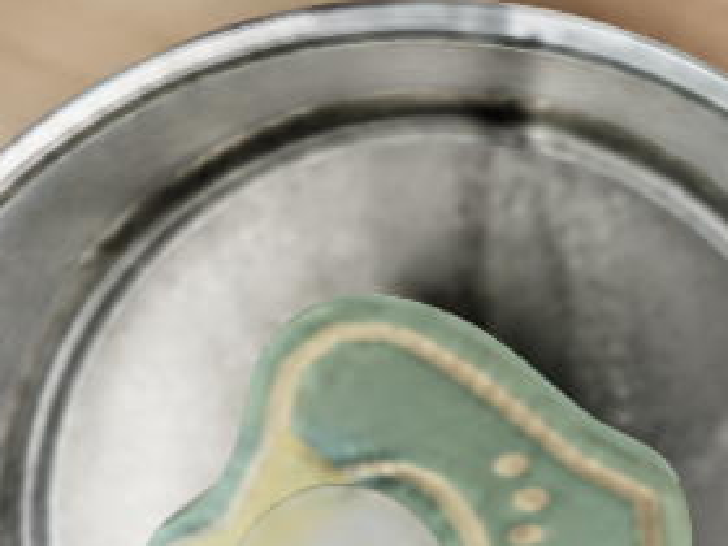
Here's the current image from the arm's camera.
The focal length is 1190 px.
measured depth of the spot at 542,16: 85 mm
the spot at 617,214 ↔ the spot at 417,427 distance: 34 mm
closer one (the spot at 432,328, the spot at 617,214): The spot at 432,328
farther target (the spot at 170,378, the spot at 417,427): The spot at 170,378
sensor-to-spot at 71,136 distance: 90 mm
